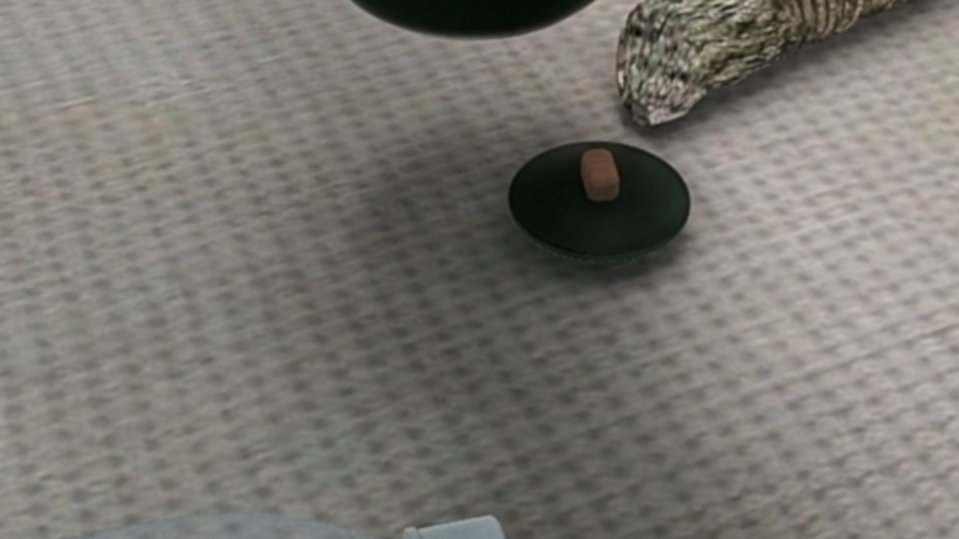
For my lab report, what is the width of the dark green teapot lid?
A: 12.2cm
B: 6.1cm
C: 24.6cm
=> B
